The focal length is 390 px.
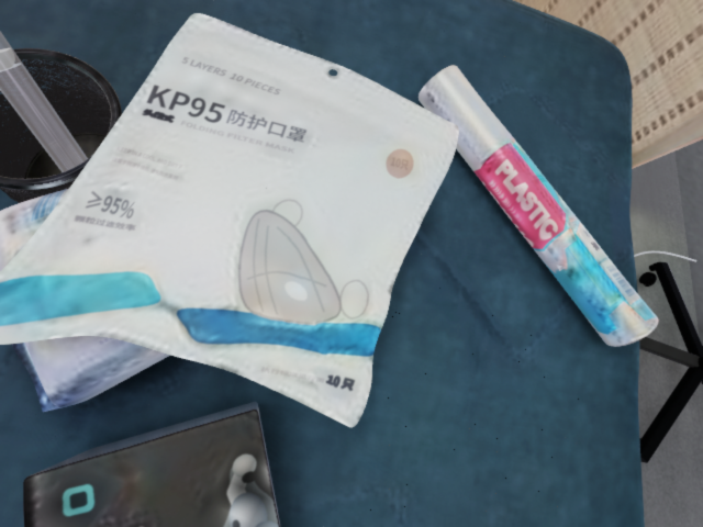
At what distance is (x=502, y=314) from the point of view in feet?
1.155

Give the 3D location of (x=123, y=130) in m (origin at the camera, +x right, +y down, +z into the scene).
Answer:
(-0.129, -0.076, 0.224)

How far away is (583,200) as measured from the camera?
0.410 m

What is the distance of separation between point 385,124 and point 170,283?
0.168 metres

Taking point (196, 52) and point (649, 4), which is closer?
point (196, 52)

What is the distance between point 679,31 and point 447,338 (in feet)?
1.598

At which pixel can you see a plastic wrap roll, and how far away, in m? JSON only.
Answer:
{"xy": [480, 136], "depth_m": 0.351}

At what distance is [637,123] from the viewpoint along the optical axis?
0.538 metres

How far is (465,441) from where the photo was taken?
1.028 ft

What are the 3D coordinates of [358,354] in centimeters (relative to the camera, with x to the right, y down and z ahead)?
(0.4, 5.0, 21.9)

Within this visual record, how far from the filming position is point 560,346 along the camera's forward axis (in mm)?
357

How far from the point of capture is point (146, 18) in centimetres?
35.1

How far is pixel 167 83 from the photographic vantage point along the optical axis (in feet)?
0.776

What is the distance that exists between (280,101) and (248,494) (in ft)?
0.733

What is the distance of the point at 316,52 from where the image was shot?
0.384 meters

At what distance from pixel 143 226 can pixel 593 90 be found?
19.69 inches

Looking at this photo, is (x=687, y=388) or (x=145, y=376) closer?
(x=145, y=376)
